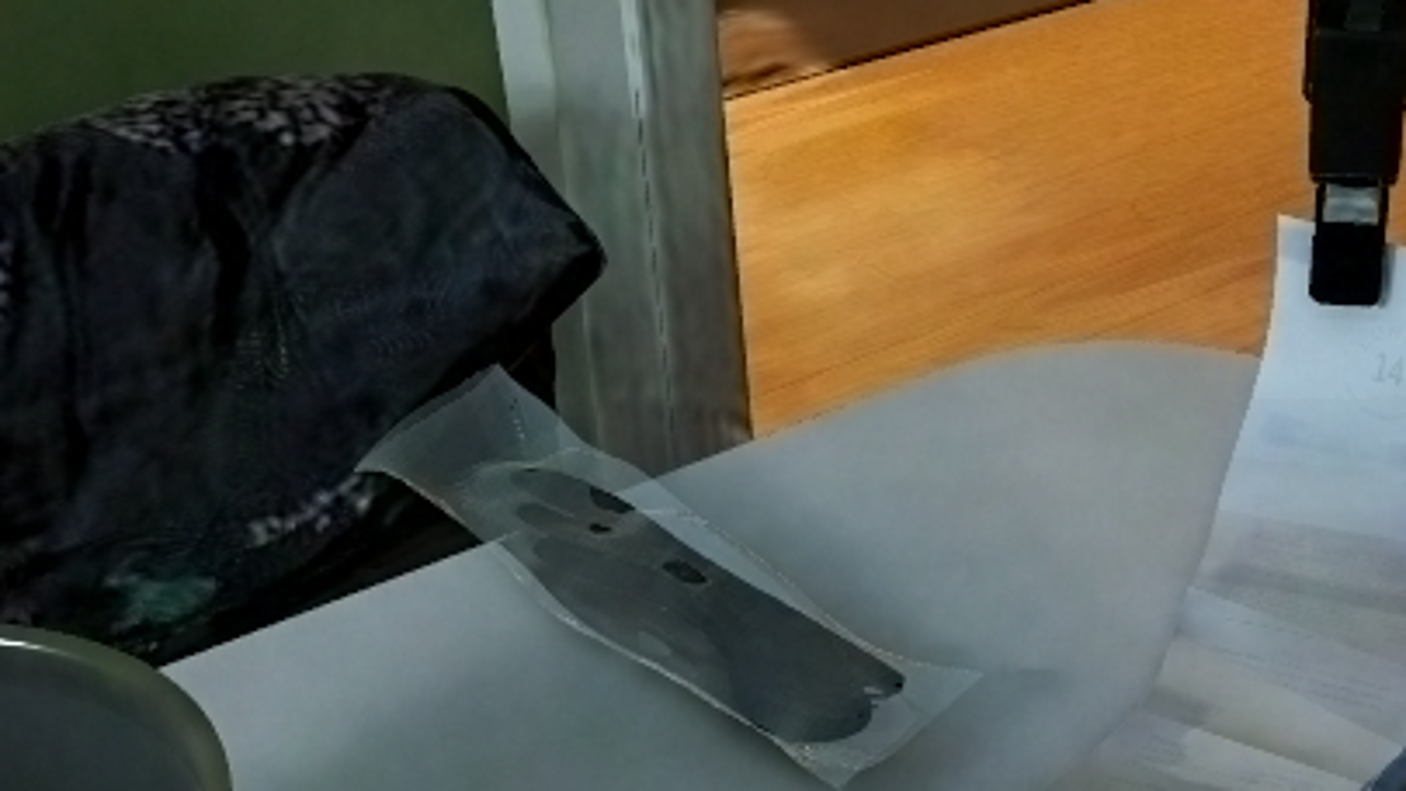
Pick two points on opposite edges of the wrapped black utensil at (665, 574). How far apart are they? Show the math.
Real span ≈ 4.6 cm
Edge pixels: (618, 649), (701, 520)
Span in pixels = √((701 - 618)² + (649 - 520)²) = 153 px
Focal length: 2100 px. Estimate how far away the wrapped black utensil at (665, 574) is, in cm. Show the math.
Depth = focal length · real span / span in pixels = 2100 · 4.6 / 153 = 63.1 cm
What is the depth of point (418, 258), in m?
1.004
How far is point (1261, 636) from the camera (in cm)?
59.2
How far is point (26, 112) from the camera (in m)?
1.081
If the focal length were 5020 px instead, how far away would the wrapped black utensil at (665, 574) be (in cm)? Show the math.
Depth = focal length · real span / span in pixels = 5020 · 4.6 / 153 = 150.9 cm
